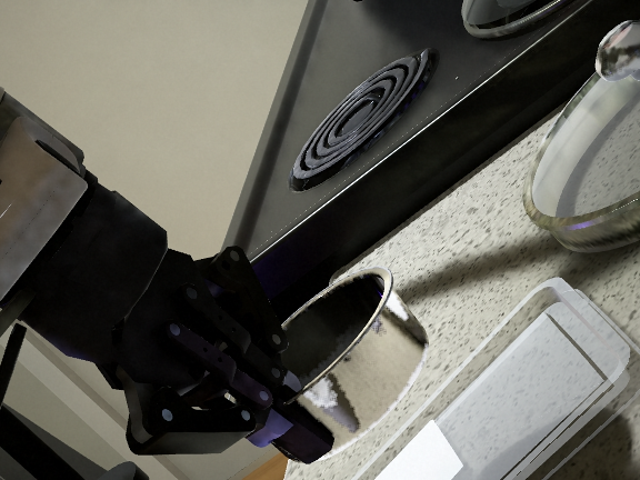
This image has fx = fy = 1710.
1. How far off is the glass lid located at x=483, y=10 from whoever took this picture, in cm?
133 cm.
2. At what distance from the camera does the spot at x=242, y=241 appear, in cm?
141 cm.
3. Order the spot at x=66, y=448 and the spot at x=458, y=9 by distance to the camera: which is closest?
The spot at x=458, y=9.
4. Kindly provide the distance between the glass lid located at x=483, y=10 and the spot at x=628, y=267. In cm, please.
41 cm.
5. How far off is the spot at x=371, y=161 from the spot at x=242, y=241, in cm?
16 cm.
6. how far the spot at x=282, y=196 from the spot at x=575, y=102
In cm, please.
36 cm.
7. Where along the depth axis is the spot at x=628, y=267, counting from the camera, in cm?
97 cm.
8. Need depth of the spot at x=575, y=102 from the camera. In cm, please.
114 cm.
